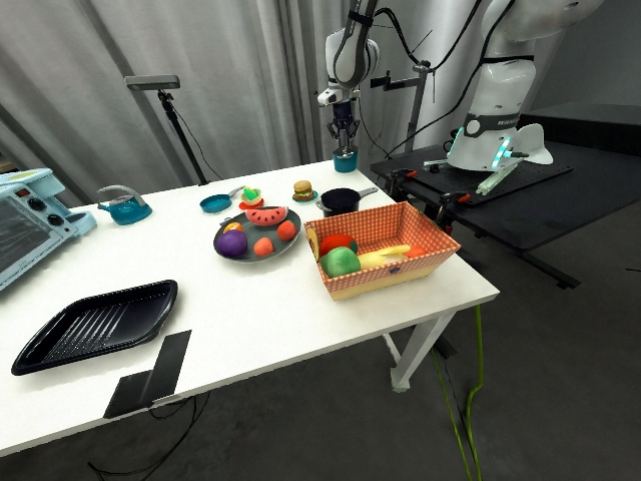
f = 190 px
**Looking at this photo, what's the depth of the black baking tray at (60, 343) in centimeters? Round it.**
Around 38 centimeters.

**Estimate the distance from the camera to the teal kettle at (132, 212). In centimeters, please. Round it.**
That's 71 centimeters.

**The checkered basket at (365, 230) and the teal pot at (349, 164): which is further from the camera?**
My answer is the teal pot.

